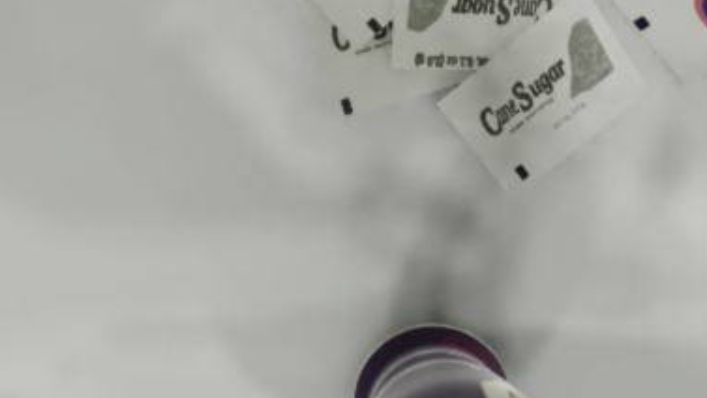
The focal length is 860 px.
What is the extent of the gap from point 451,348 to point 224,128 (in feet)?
0.316

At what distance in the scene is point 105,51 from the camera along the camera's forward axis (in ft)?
0.866

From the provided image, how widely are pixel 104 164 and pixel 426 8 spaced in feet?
0.360

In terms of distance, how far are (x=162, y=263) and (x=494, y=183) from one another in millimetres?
107

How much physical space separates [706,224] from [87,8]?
20.3 centimetres

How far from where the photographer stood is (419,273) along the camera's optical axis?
0.887 ft

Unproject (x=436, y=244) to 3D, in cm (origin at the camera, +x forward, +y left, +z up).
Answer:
(27.0, -2.6, -1.4)

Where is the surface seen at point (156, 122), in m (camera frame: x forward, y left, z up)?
(0.266, 0.061, 0.024)

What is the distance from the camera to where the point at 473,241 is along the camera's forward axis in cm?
27.0

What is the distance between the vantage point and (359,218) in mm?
269

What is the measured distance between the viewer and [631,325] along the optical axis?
0.895ft

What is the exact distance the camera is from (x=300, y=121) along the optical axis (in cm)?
26.7

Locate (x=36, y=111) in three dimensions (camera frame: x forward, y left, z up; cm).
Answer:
(26.5, 9.8, 2.7)

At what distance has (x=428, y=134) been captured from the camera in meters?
0.268

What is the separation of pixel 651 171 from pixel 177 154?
14.7cm

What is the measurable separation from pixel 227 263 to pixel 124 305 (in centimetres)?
3.5

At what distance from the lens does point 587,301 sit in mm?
272

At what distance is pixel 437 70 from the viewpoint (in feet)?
0.869
